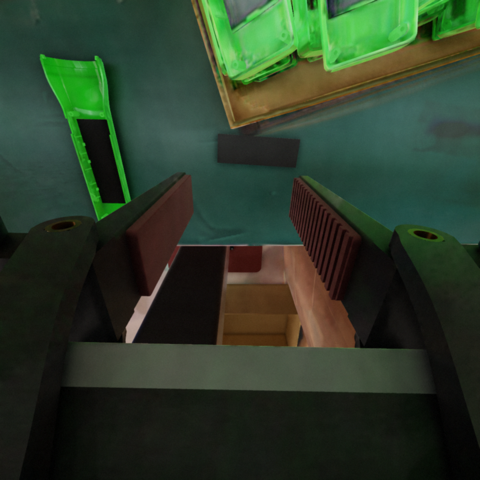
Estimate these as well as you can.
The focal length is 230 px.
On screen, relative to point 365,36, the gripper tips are lower.
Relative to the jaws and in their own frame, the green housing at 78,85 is 166mm to the left, 69mm up and 156mm forward.
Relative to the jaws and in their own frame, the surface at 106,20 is 127mm to the left, 120mm up and 163mm forward.
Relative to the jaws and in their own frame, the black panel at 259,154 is 22mm to the right, 1mm up and 158mm forward.
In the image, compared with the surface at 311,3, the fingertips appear lower.
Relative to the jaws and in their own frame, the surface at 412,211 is 225mm to the right, 69mm down and 161mm forward.
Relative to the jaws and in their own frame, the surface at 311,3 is 43mm to the right, 101mm up and 71mm forward.
